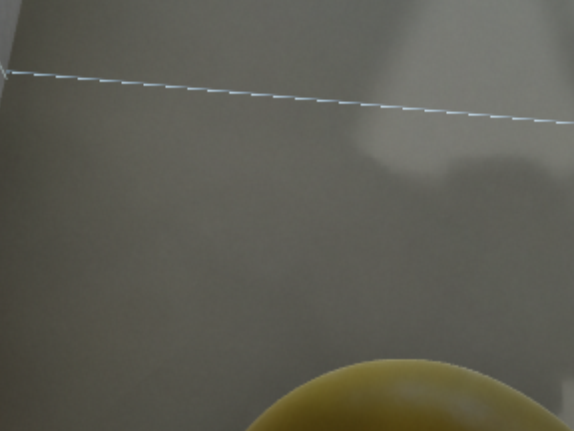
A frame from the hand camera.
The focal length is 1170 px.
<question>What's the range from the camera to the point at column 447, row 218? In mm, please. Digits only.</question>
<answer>270</answer>
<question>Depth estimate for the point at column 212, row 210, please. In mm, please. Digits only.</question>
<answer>273</answer>
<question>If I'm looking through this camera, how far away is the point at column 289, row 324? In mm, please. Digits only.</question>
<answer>262</answer>
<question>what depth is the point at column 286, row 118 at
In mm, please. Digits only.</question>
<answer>282</answer>
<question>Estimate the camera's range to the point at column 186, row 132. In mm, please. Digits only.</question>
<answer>281</answer>
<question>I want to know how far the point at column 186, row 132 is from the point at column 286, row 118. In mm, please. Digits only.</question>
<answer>24</answer>
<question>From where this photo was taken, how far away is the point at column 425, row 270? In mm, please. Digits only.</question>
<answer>265</answer>
